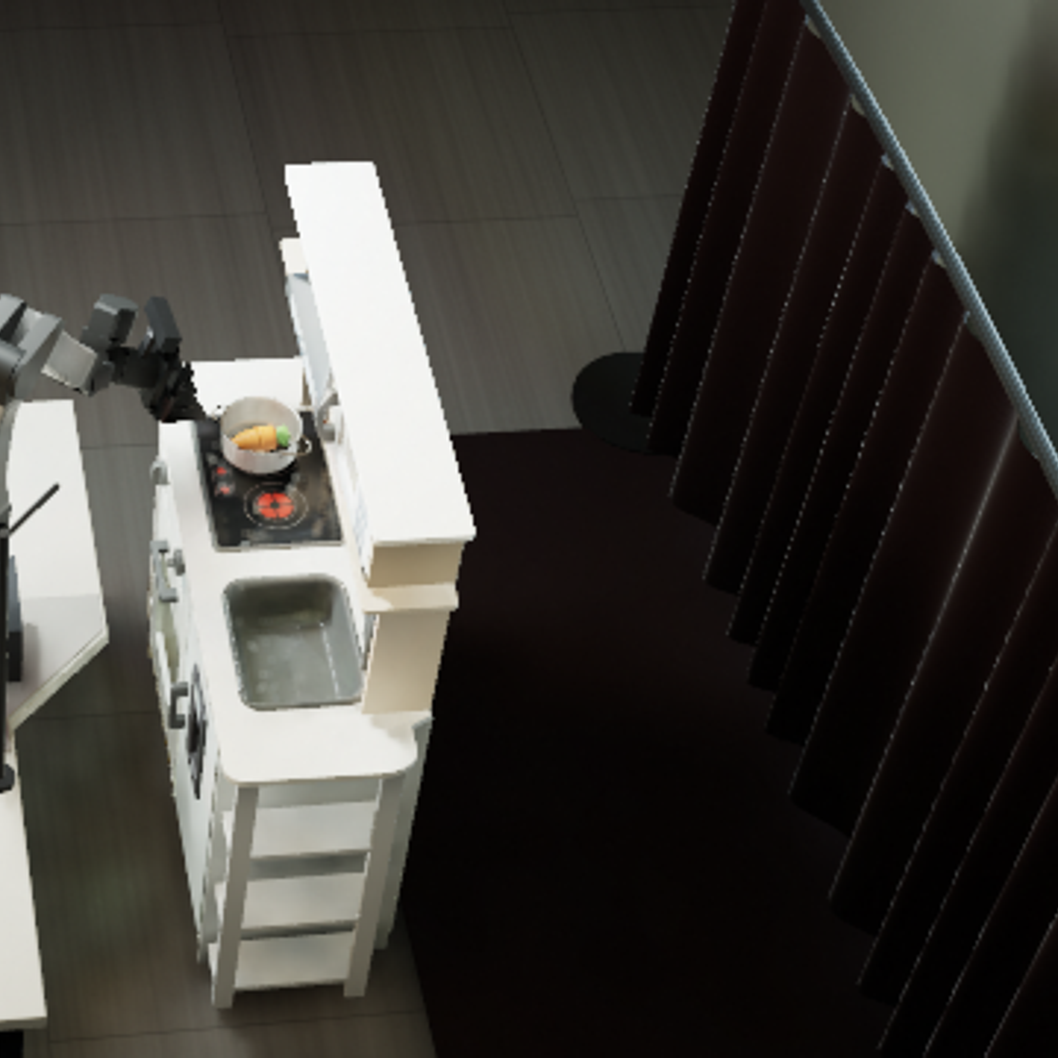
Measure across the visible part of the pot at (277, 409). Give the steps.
Actual span ≈ 12.6 cm
Edges: (223, 446), (302, 420)
Apparent span = sqrt((302 - 223)^2 + (446 - 420)^2) = 83 px
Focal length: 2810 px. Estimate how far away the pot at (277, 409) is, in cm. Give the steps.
Depth = focal length * actual span / apparent span = 2810 * 12.6 / 83 = 426.6 cm
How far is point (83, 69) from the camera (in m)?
5.627
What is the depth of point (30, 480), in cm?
423.0
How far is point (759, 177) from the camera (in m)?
4.371
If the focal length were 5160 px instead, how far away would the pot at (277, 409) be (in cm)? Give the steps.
Depth = focal length * actual span / apparent span = 5160 * 12.6 / 83 = 783.3 cm
